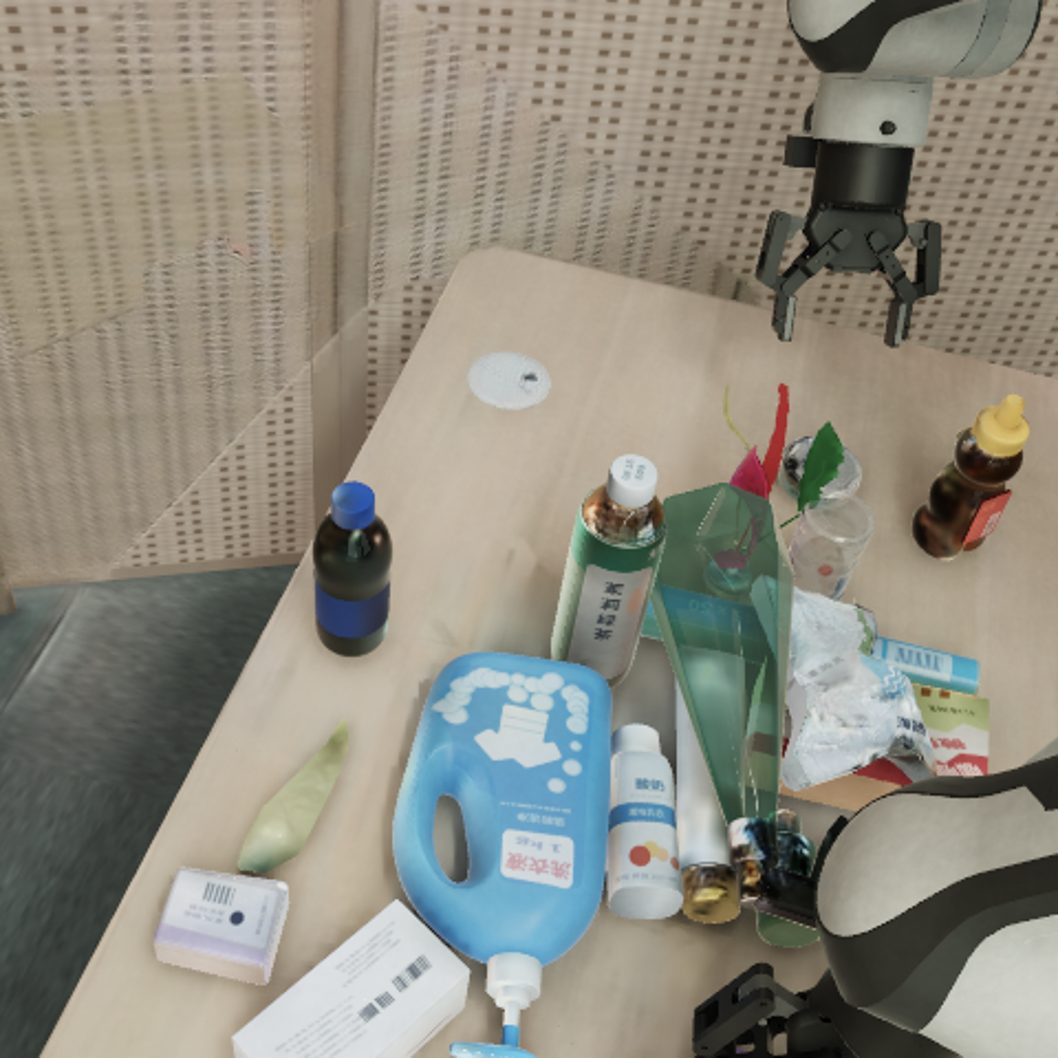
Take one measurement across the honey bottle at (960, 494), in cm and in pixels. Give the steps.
True size ≈ 6.1 cm
Endpoints: (934, 480), (1000, 516)
Apparent size = sqrt((1000 - 934)^2 + (516 - 480)^2) = 75 px
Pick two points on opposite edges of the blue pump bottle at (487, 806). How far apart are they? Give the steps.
True size ≈ 13.8 cm
Endpoints: (397, 800), (608, 815)
Apparent size = sqrt((608 - 397)^2 + (815 - 800)^2) = 212 px
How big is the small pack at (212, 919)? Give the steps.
True size ≈ 7.4 cm
Endpoints: (163, 908), (279, 935)
Apparent size = sqrt((279 - 163)^2 + (935 - 908)^2) = 119 px
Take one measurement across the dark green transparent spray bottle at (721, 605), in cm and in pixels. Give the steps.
True size ≈ 20.5 cm
Endpoints: (710, 780), (730, 484)
Apparent size = sqrt((730 - 710)^2 + (780 - 484)^2) = 297 px
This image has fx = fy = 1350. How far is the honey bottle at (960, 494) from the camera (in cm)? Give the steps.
Distance from the camera = focal length * true size / apparent size = 1350 * 6.1 / 75 = 109.8 cm
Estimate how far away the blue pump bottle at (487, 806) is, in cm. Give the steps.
Distance from the camera = focal length * true size / apparent size = 1350 * 13.8 / 212 = 87.9 cm
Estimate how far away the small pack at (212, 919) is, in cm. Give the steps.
Distance from the camera = focal length * true size / apparent size = 1350 * 7.4 / 119 = 83.9 cm
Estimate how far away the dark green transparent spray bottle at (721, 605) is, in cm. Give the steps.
Distance from the camera = focal length * true size / apparent size = 1350 * 20.5 / 297 = 93.2 cm
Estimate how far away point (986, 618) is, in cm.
109.1
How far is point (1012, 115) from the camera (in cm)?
145.1
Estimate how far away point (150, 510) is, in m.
1.770
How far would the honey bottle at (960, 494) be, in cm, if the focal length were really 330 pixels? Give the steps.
Distance from the camera = focal length * true size / apparent size = 330 * 6.1 / 75 = 26.8 cm
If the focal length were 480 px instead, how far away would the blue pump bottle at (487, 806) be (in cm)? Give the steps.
Distance from the camera = focal length * true size / apparent size = 480 * 13.8 / 212 = 31.2 cm
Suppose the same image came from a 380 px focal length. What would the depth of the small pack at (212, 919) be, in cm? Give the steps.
Distance from the camera = focal length * true size / apparent size = 380 * 7.4 / 119 = 23.6 cm
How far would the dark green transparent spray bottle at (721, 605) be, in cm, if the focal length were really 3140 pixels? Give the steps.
Distance from the camera = focal length * true size / apparent size = 3140 * 20.5 / 297 = 216.7 cm
